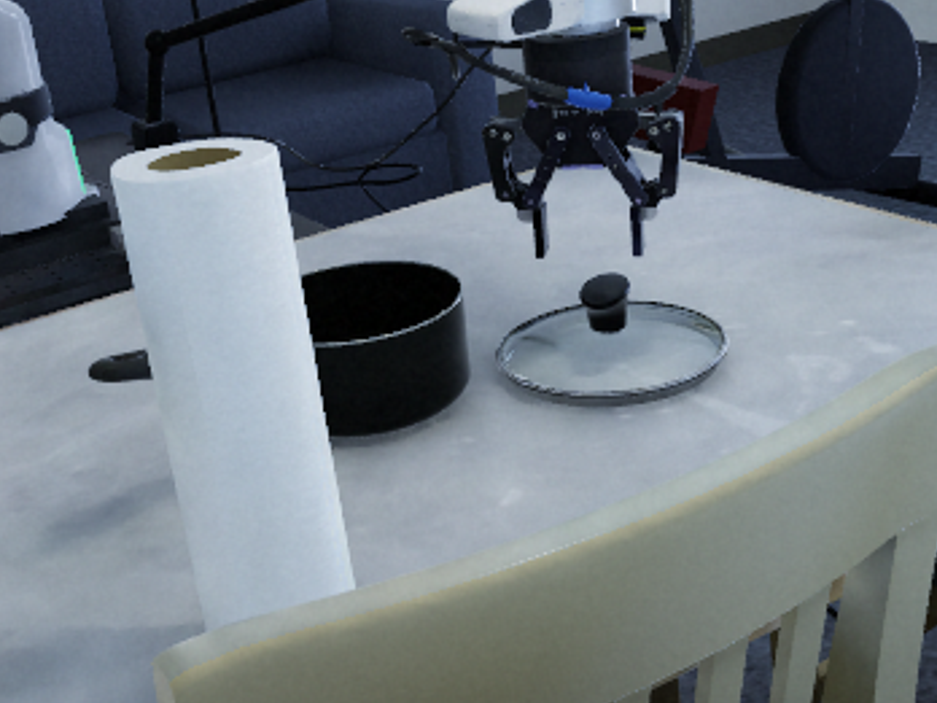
**Question:** Estimate the physical length of the clear glass lid near (609, 354) from the picture. Report lengths in m.
**Answer:** I'd guess 0.166 m.

